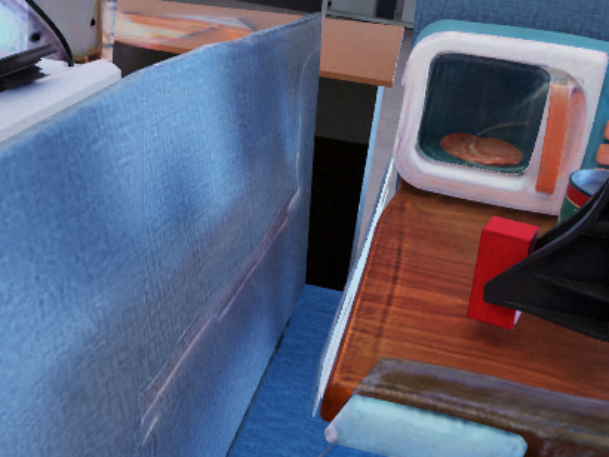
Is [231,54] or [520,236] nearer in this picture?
[520,236]

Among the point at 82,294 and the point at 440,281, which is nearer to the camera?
the point at 82,294

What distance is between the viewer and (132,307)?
19.34 inches

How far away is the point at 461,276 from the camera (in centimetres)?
52.2

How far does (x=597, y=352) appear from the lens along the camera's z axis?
0.45 meters

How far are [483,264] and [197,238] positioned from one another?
0.857 ft

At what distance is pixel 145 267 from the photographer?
50.8 cm

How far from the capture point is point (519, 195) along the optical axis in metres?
0.62

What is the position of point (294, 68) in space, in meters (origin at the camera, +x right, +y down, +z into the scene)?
(-0.011, -0.174, 0.762)

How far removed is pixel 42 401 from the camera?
1.329 ft

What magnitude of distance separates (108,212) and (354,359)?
18.8 cm

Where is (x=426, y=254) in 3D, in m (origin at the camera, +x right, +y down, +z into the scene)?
(0.096, 0.020, 0.547)

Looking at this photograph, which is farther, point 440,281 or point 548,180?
point 548,180

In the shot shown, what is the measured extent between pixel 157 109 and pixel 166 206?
0.07 m

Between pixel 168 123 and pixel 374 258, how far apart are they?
0.19m

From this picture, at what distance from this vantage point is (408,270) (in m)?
0.52

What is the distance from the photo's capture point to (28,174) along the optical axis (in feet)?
1.28
